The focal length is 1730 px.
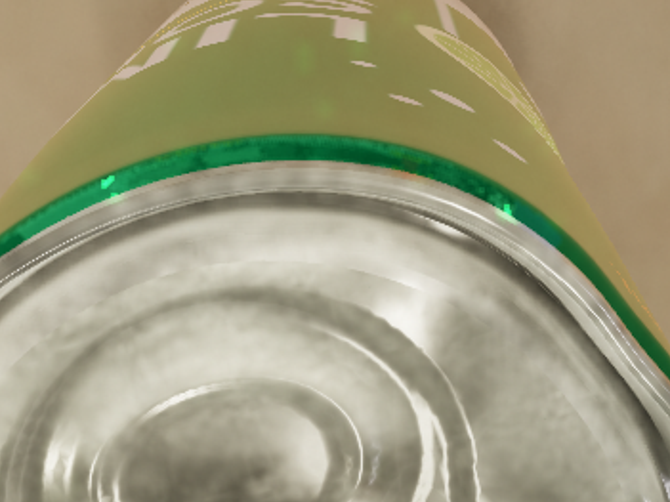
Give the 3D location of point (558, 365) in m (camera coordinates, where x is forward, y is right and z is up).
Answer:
(0.093, 0.012, -0.006)

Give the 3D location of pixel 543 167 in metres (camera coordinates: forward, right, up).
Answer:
(0.115, 0.014, 0.006)

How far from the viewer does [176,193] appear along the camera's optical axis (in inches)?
3.43

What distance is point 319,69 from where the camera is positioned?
0.381 ft

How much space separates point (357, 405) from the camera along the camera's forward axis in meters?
0.091

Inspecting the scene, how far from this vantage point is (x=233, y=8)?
0.495ft

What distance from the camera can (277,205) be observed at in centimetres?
9.4

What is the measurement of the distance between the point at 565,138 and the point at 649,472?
13.1 cm

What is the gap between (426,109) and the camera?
10.9 cm

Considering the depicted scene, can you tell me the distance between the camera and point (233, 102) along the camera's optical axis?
0.346 ft

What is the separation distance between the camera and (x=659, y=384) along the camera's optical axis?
0.089m

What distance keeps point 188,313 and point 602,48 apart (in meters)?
0.136

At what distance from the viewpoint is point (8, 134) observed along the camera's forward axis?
8.77 inches

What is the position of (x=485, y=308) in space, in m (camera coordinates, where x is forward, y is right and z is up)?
(0.091, 0.008, -0.003)
